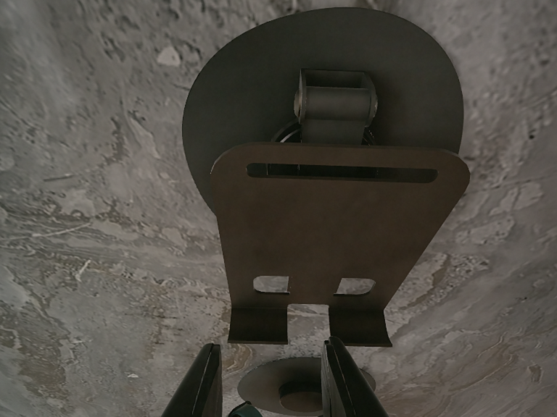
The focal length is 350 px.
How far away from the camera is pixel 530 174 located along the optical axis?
11.4cm

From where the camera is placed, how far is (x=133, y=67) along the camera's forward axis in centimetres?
9.4

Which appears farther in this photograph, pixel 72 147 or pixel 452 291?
pixel 452 291

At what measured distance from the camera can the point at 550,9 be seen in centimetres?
8.3

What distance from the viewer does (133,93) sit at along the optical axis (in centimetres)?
9.8

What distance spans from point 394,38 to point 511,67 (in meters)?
0.034

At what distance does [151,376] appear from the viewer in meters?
0.215

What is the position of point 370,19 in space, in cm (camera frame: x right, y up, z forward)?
(2.2, 4.6, 8.4)

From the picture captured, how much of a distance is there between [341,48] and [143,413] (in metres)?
0.277

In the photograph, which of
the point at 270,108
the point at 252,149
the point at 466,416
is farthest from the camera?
the point at 466,416

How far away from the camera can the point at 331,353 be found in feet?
0.281

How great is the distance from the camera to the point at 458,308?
0.164 metres

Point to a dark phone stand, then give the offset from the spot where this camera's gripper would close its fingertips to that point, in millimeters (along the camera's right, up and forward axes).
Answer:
[378, 130], offset (32, 65, 4)

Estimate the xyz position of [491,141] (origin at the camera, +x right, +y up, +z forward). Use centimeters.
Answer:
(6.5, 2.1, 10.6)

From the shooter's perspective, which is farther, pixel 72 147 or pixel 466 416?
pixel 466 416

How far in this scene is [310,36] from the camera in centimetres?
8.7

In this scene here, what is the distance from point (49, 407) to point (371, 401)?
278mm

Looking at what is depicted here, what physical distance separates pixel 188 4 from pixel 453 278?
0.141 m
